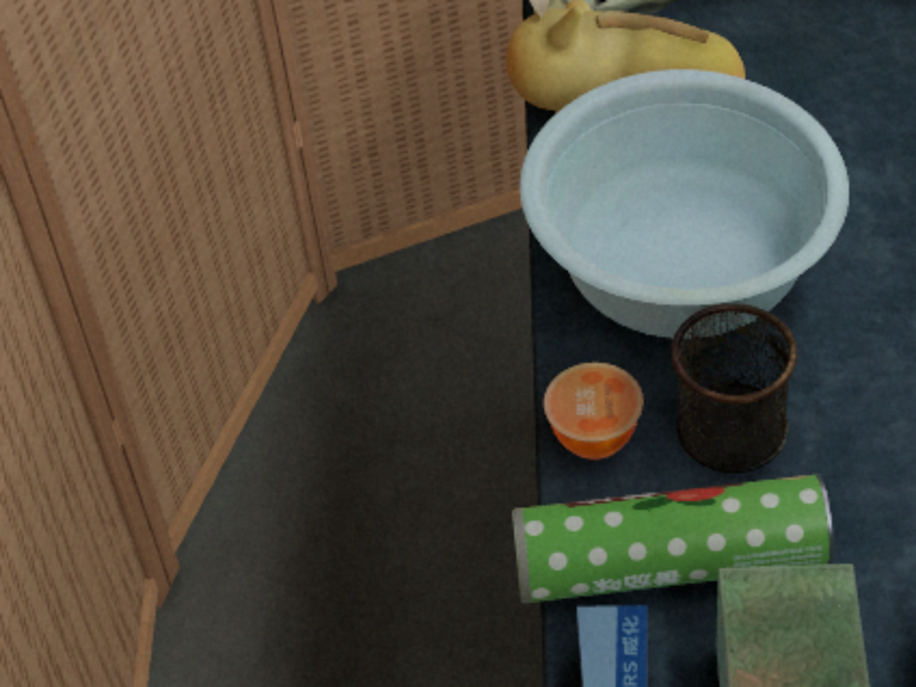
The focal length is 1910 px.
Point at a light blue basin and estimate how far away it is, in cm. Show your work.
Pixel: (651, 225)
Opposite edges: (581, 293), (779, 95)
Span in the image = √((779 − 581)² + (293 − 95)²) = 280 px
True span ≈ 24.7 cm
Depth = focal length × true span ÷ span in the image = 1910 × 24.7 ÷ 280 = 168.5 cm
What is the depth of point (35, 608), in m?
1.741
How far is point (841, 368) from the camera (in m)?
1.569
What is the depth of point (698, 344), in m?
1.497
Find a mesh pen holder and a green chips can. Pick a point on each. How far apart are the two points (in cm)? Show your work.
Mesh pen holder: at (718, 430), depth ≈ 145.9 cm
Green chips can: at (705, 541), depth ≈ 138.0 cm
Offset in the image plane ≈ 7.0 cm
Depth offset = 145.9 − 138.0 = 7.9 cm
Straight-line distance = √(offset in the image plane² + depth offset²) = √(7.0² + 7.9²) = 10.6 cm
